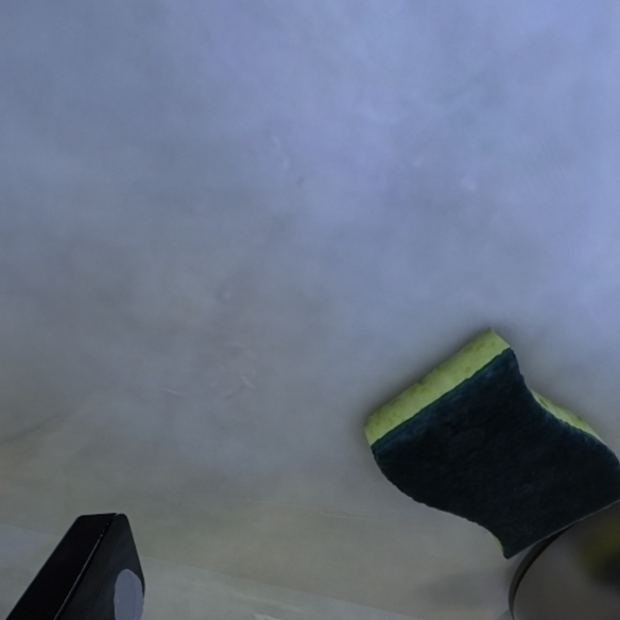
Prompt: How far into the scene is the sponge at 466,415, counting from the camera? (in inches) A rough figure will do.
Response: 6 in

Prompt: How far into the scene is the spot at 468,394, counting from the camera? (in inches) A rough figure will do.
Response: 6 in

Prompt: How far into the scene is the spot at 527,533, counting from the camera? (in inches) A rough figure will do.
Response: 7 in

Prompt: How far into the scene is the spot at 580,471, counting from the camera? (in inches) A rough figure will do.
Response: 7 in

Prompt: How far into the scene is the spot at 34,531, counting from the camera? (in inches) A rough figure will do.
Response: 8 in

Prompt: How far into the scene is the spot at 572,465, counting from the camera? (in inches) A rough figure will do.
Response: 7 in

